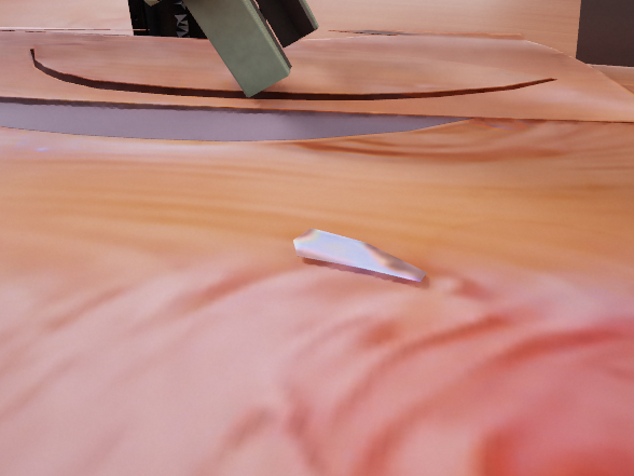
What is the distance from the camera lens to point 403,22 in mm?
1914

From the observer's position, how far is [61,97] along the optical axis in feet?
0.906

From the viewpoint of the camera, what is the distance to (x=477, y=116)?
0.260 meters

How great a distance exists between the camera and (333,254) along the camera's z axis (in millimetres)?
159

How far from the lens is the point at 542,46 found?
42.4 centimetres

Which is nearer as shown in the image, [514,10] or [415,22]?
[415,22]

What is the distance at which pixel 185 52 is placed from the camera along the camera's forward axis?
0.368 m

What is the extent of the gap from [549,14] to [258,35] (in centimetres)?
204.1

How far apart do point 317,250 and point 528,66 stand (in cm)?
24.7

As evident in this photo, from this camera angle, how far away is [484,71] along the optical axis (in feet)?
1.082

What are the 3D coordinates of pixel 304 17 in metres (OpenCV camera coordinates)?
(-0.007, -0.122, 0.339)

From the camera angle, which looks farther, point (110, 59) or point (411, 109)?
point (110, 59)

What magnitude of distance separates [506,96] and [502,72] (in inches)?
1.83

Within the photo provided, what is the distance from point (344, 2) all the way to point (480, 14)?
1.568 feet

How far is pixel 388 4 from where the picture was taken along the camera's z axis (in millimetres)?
2121

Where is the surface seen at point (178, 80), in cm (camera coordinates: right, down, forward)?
(-6.8, -7.7, 29.8)

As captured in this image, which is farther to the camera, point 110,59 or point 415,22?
point 415,22
